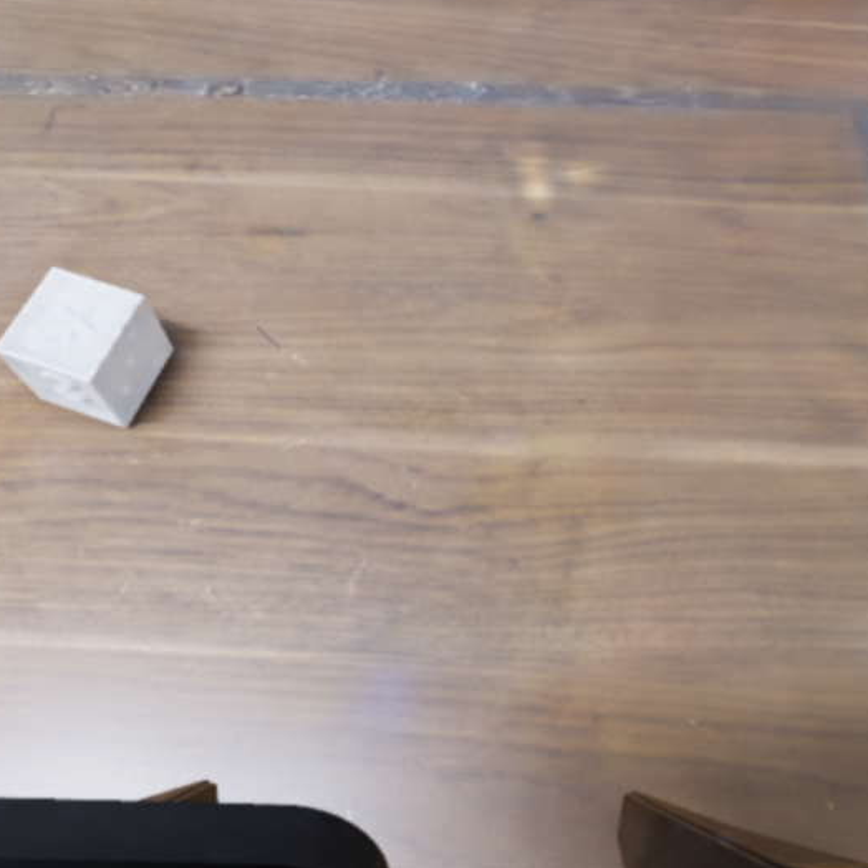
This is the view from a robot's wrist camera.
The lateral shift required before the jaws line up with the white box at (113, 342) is 16 cm to the left.
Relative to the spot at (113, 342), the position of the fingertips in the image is lower.
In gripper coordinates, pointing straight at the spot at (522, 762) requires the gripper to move down.
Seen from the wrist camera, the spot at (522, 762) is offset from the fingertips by 4 cm to the right.
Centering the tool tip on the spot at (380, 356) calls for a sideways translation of 3 cm to the left.
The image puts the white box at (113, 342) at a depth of 38 cm.
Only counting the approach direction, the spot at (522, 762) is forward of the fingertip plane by 16 cm.
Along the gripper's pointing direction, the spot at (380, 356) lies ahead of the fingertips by 31 cm.
